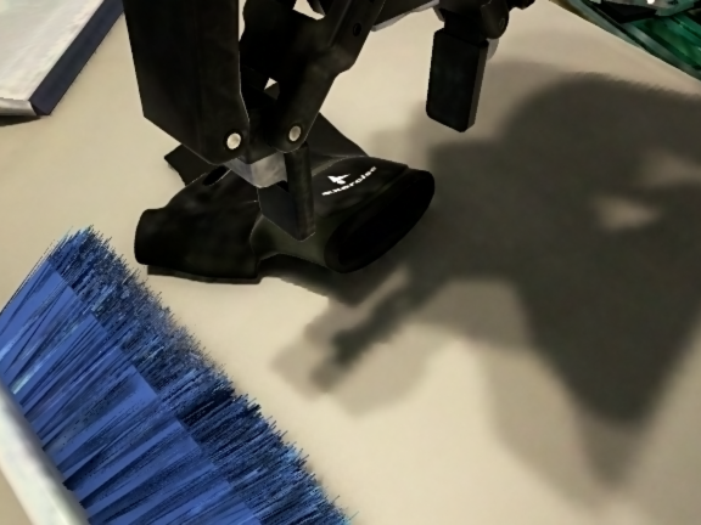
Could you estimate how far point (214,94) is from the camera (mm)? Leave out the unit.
112

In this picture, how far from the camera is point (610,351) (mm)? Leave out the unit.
226

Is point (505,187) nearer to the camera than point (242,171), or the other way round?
point (242,171)

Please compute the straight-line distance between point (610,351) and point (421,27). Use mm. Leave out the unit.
318

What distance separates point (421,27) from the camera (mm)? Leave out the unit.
429

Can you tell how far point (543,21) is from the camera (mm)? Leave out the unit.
426

